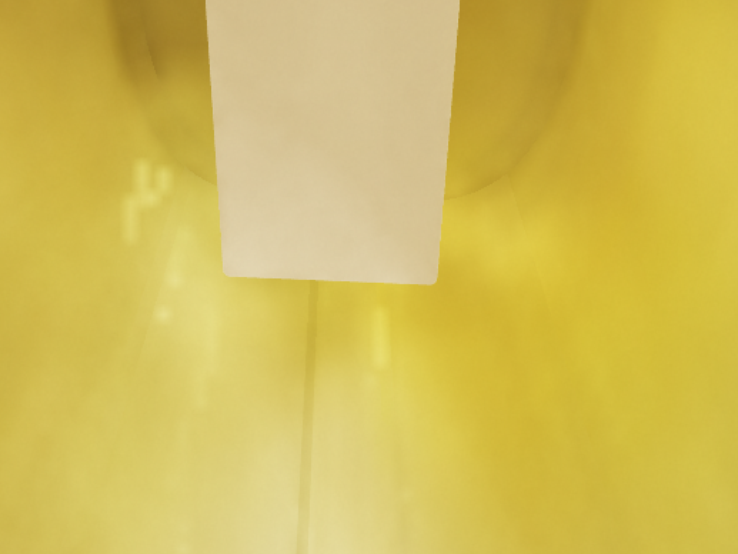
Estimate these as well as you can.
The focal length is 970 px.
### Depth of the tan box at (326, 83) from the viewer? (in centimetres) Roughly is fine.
23 centimetres

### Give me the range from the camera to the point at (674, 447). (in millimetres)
257 millimetres

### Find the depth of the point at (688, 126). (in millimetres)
265 millimetres

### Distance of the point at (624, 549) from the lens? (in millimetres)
259 millimetres

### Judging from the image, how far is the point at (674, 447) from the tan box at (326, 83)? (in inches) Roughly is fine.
5 inches

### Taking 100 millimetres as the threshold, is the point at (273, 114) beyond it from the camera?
yes

